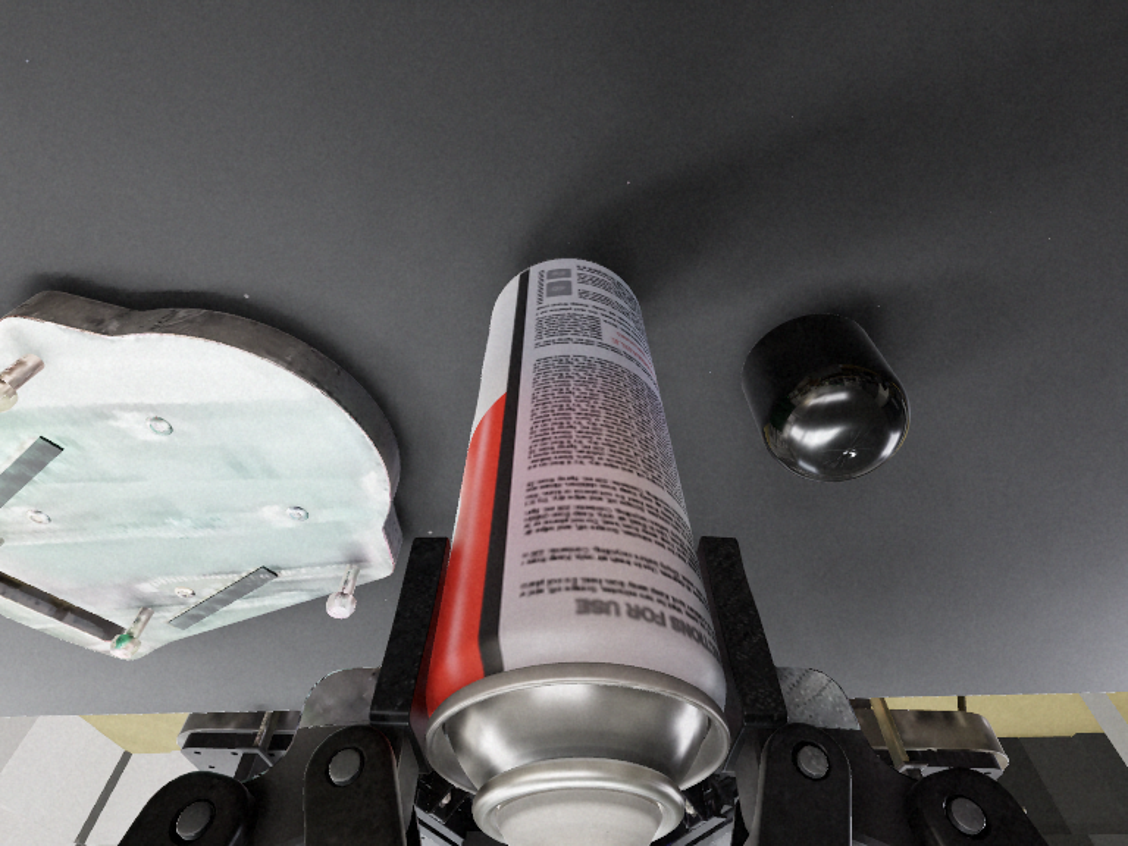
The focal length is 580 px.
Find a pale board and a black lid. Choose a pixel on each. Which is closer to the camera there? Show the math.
Pale board: pixel (238, 476), depth ~ 26.3 cm
Black lid: pixel (814, 360), depth ~ 20.8 cm
Comparison: 20.8 < 26.3
Answer: black lid
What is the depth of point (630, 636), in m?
0.087
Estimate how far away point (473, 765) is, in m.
0.091
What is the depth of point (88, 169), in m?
0.198
